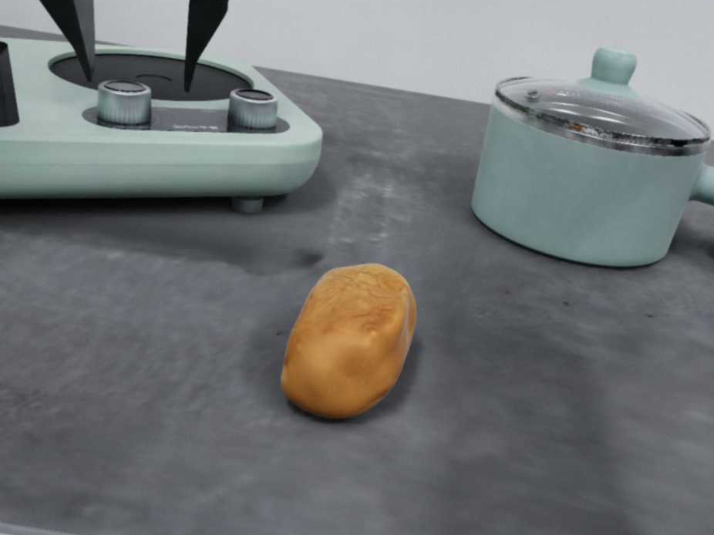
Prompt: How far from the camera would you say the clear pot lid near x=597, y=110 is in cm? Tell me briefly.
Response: 53.3 cm, roughly.

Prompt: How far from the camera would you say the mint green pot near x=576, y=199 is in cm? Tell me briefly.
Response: 53.7 cm, roughly.

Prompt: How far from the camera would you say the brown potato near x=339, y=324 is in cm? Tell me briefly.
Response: 33.4 cm, roughly.

